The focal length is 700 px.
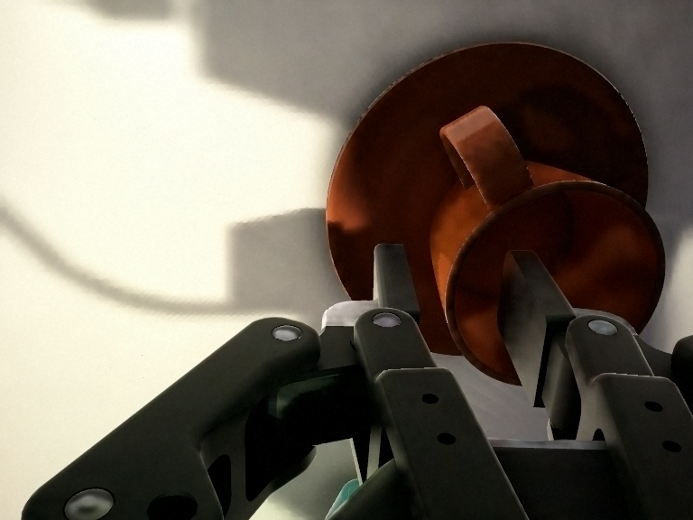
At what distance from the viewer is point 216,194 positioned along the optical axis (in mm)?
206

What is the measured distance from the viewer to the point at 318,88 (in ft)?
0.648

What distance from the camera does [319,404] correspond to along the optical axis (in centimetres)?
12.3

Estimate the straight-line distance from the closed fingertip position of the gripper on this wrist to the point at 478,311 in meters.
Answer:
0.040

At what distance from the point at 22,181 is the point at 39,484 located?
108mm

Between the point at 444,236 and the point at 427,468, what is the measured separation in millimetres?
107

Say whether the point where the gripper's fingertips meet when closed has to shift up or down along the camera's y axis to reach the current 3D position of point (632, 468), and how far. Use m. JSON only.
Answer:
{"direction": "down", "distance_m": 0.021}

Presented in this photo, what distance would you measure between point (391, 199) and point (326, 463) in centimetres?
10.5

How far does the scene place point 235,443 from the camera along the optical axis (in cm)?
10.6

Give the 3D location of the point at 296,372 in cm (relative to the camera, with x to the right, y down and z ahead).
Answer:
(-0.8, 1.9, 11.7)

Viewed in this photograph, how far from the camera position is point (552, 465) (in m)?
0.097

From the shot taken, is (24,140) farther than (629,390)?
Yes

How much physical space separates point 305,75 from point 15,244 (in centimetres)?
9.8

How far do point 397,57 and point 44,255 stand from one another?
0.118m

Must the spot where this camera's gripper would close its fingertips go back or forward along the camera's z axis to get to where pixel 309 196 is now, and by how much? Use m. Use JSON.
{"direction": "forward", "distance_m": 0.035}

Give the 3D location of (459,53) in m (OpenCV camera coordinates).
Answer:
(0.030, -0.054, 0.184)

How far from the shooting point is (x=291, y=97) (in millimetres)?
197

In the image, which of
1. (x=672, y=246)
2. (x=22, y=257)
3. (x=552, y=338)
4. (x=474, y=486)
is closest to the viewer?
(x=474, y=486)

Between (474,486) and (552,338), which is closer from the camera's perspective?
(474,486)

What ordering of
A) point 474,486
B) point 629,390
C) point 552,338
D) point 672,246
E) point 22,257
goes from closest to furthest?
point 474,486 < point 629,390 < point 552,338 < point 22,257 < point 672,246

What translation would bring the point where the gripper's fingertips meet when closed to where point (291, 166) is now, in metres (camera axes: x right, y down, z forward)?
(-0.042, -0.033, 0.031)

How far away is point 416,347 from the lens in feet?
0.392

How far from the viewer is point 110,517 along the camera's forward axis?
0.081m

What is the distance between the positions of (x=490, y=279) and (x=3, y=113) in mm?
148

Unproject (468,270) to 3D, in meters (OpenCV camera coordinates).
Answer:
(0.038, 0.003, 0.215)

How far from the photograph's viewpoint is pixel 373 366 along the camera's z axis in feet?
0.374

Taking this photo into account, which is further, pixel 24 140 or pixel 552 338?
pixel 24 140
